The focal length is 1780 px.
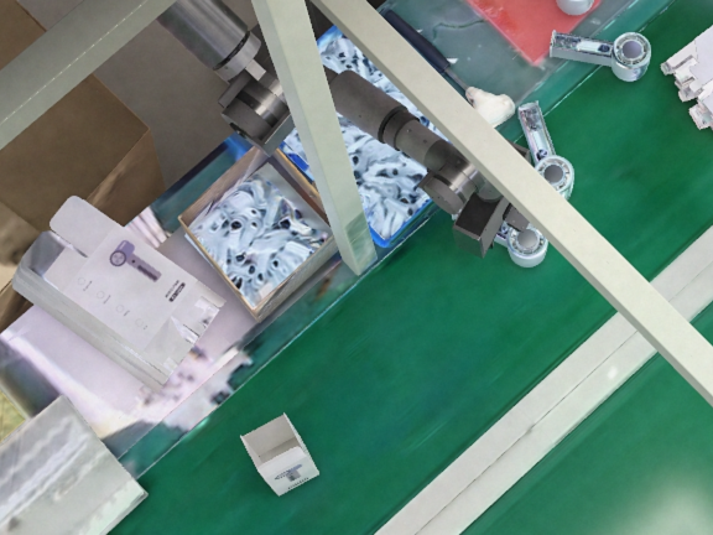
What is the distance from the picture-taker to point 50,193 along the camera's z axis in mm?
2985

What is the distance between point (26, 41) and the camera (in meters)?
3.08

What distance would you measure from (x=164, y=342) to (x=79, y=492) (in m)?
0.25

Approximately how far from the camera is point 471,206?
247.9cm

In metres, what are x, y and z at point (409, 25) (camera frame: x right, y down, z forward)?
(0.082, -0.376, 2.764)

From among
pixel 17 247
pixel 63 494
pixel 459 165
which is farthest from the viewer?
pixel 17 247

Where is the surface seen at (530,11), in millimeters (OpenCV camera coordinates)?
(271, -398, 2769)

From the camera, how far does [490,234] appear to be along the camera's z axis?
2.51 metres

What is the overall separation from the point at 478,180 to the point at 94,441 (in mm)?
720

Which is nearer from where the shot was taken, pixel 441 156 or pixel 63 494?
pixel 441 156

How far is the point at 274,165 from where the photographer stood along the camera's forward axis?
2.73 meters

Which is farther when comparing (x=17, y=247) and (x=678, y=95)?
(x=17, y=247)

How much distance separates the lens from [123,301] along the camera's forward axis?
8.650 feet

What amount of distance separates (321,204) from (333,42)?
267mm

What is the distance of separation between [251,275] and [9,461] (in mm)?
448

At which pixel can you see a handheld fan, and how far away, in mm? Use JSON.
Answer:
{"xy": [630, 67], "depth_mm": 2670}

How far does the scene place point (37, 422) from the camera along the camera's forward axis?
2631mm

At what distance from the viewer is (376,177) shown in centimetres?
267.5
